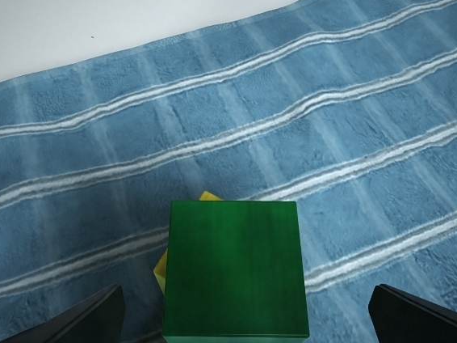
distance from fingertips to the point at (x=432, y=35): 32.3cm
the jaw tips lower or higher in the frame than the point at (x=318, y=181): lower
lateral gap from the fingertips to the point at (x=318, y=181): right by 6.0cm
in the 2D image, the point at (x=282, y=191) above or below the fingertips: above
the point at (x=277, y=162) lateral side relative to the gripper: right
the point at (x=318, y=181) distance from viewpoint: 27.8cm
